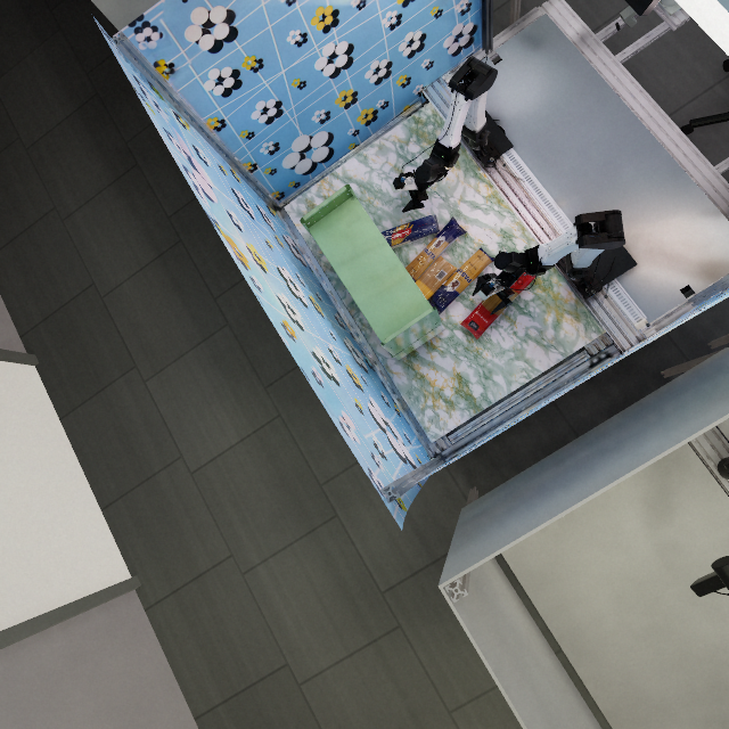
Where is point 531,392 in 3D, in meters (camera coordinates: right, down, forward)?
(0.581, 0.097, 1.856)

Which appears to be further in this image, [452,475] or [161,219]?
[161,219]

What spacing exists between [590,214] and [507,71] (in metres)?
0.88

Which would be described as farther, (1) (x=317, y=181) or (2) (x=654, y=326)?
(1) (x=317, y=181)

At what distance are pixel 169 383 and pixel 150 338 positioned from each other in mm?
290

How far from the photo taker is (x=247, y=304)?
9.702 ft

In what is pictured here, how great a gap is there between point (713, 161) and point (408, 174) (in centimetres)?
165.7

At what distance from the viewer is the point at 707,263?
1767 millimetres

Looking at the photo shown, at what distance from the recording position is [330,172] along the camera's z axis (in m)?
2.16

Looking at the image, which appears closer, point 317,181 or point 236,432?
point 317,181

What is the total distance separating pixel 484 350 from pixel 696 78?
1.92m

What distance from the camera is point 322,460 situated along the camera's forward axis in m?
2.75

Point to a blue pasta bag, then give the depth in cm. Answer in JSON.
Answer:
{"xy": [395, 237], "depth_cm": 197.5}

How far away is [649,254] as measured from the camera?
5.940 ft

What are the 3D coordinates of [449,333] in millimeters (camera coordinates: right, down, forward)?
(307, -113, 1928)

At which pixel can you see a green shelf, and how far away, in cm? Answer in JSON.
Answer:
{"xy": [347, 220], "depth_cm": 177.2}

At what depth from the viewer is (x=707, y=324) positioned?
243.8 cm

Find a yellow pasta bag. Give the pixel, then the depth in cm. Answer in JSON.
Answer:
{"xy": [435, 276], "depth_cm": 193.0}

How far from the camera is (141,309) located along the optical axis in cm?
310.2

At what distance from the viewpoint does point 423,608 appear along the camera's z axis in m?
2.55
